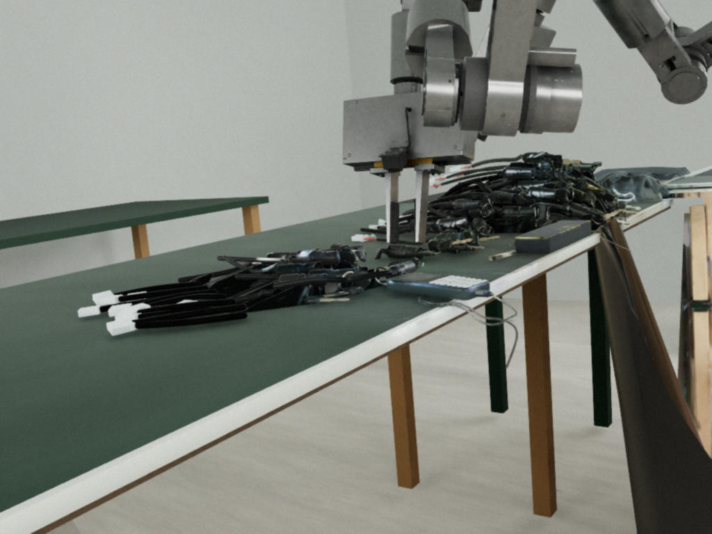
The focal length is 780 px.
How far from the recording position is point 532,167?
1.439 m

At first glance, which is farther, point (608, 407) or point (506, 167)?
point (608, 407)

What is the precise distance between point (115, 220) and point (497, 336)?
1.280m

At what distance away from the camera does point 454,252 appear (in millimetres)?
1165

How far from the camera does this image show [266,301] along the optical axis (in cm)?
89.0

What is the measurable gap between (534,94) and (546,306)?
1192mm

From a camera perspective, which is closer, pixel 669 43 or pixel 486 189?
pixel 669 43

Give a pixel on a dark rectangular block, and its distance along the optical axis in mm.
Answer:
[560, 238], 1135 mm

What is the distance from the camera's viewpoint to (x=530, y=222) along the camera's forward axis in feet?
4.322

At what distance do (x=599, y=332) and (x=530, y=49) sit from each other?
181.7 cm

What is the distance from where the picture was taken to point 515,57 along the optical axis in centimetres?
70.0

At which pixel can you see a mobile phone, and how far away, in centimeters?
[452, 287], 84.1 centimeters

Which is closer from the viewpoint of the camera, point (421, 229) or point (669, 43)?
point (421, 229)

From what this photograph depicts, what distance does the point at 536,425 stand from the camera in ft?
6.164

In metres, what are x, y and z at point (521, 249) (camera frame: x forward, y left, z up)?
(1.124, -0.238, 0.025)

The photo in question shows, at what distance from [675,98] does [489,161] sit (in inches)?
17.00

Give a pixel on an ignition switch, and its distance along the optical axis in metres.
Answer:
(406,268), 0.973 metres

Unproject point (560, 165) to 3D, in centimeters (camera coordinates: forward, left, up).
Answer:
(139.4, -36.6, 18.2)

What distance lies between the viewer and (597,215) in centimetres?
129.9

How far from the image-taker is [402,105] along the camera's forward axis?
0.974m
